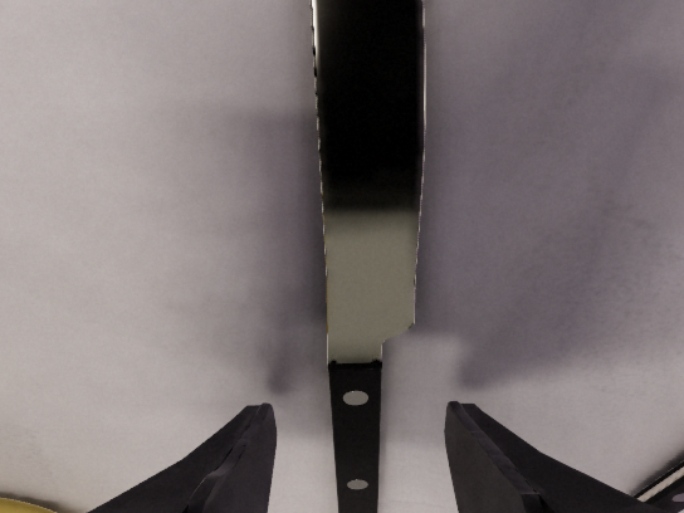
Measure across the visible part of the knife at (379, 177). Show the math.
Physical span ~ 1.8 cm
Edge pixels: (320, 180), (423, 175)
Span in the image = sqrt((423 - 320)**2 + (180 - 175)**2) = 103 px
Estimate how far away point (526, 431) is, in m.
0.168
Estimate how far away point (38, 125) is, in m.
0.100
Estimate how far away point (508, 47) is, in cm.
9.0
